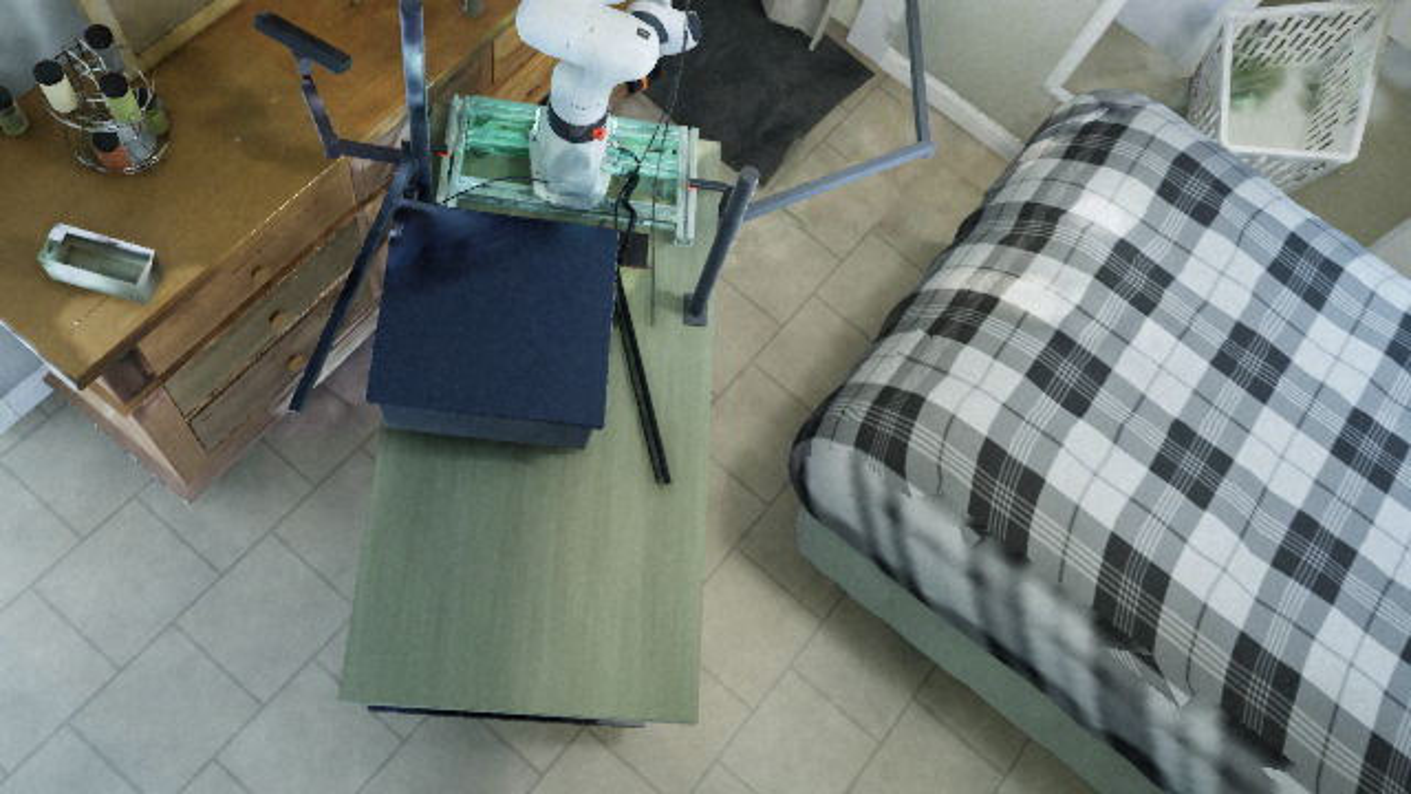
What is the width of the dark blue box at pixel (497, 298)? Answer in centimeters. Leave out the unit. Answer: 40
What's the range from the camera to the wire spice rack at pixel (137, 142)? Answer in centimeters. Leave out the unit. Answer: 212
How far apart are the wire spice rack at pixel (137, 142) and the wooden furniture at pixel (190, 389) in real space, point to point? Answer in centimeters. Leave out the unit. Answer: 52
